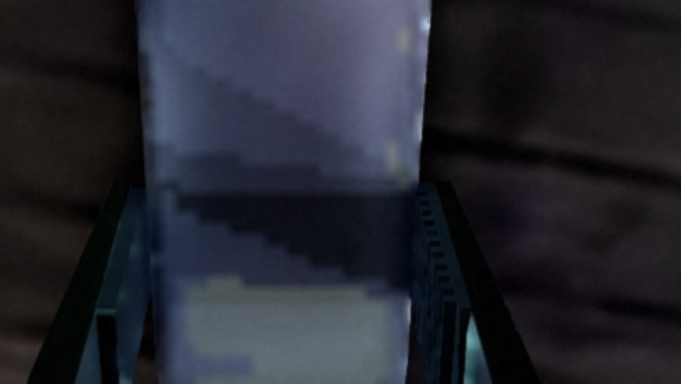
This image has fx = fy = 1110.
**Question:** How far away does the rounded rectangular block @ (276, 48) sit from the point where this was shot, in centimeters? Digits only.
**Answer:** 19.5

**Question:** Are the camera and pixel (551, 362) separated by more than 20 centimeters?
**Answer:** Yes

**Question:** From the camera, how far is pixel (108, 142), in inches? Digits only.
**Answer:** 8.7

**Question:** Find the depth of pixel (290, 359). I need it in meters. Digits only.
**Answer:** 0.225

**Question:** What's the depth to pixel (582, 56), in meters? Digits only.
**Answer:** 0.227

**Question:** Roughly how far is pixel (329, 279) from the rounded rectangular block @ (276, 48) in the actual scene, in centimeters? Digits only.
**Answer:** 5.0

